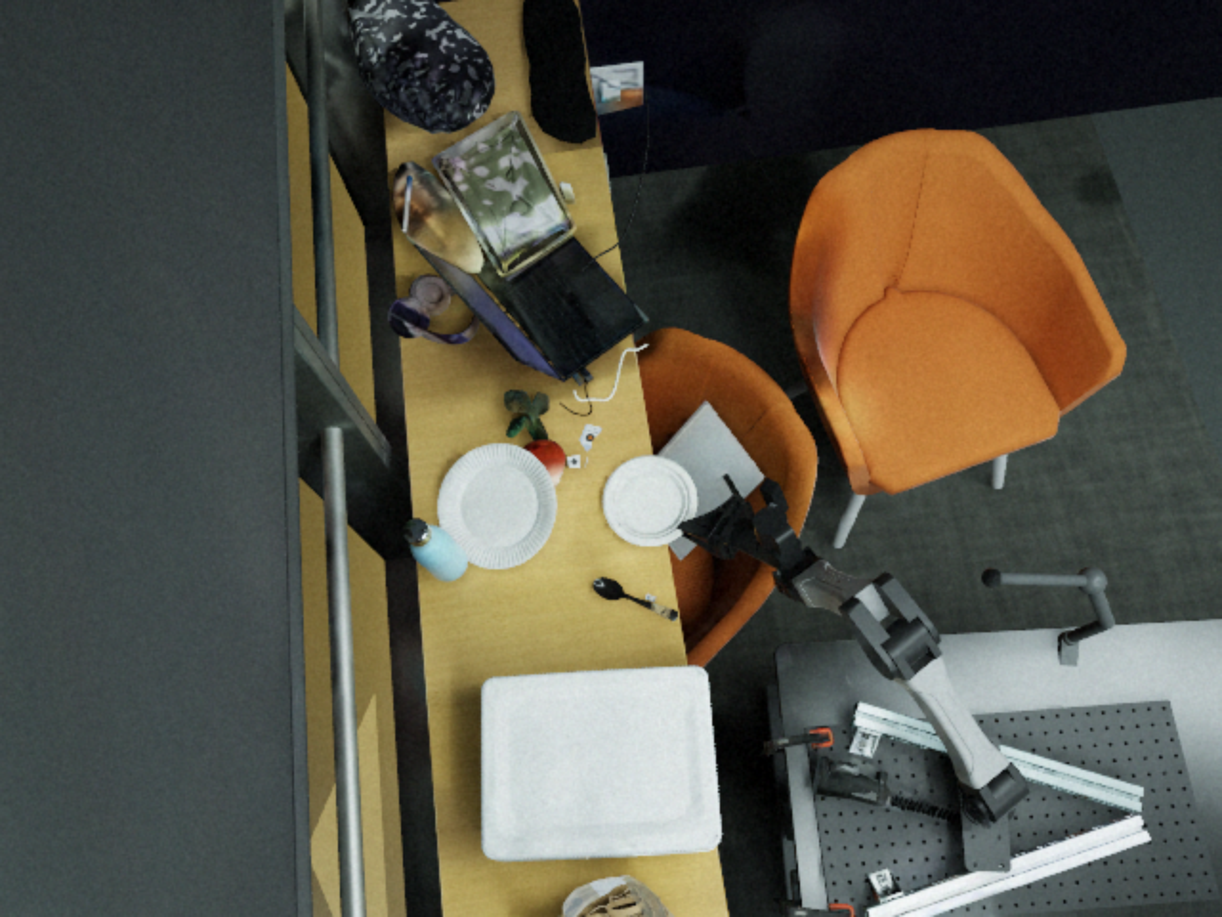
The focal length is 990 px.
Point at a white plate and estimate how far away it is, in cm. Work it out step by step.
Location: (655, 503)
Edge pixels: (603, 500), (696, 500)
Apparent span = 696 − 603 = 93 px
Actual span ≈ 17.1 cm
Depth = focal length × actual span / apparent span = 990 × 17.1 / 93 = 182.0 cm
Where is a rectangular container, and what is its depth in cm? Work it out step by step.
Location: (505, 163)
Edge pixels: (466, 221), (549, 171)
Apparent span = √((549 − 466)² + (221 − 171)²) = 97 px
Actual span ≈ 20.1 cm
Depth = focal length × actual span / apparent span = 990 × 20.1 / 97 = 205.1 cm
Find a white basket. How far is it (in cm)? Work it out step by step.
Location: (604, 738)
Edge pixels: (481, 770), (715, 757)
Apparent span = √((715 − 481)² + (770 − 757)²) = 234 px
Actual span ≈ 36.0 cm
Depth = focal length × actual span / apparent span = 990 × 36.0 / 234 = 152.3 cm
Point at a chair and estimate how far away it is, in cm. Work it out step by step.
Location: (942, 276)
Edge pixels: (800, 365), (1082, 259)
Apparent span = √((1082 − 800)² + (365 − 259)²) = 301 px
Actual span ≈ 64.2 cm
Depth = focal length × actual span / apparent span = 990 × 64.2 / 301 = 211.2 cm
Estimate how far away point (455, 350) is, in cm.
193.6
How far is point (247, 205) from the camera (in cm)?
125.1
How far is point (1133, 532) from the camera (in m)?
2.536
